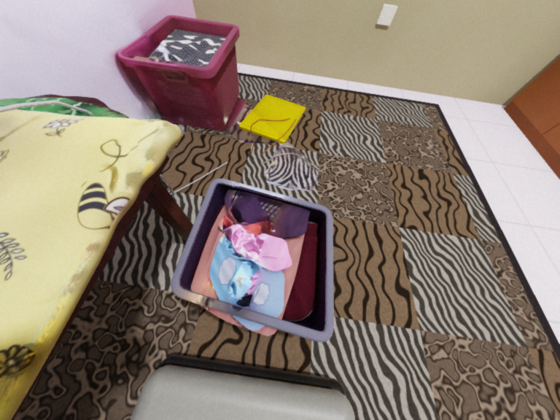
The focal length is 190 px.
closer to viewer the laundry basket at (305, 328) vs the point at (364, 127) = The laundry basket at (305, 328)
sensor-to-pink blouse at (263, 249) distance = 0.494 metres
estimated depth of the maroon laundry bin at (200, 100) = 0.923 metres
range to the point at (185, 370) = 0.434 metres
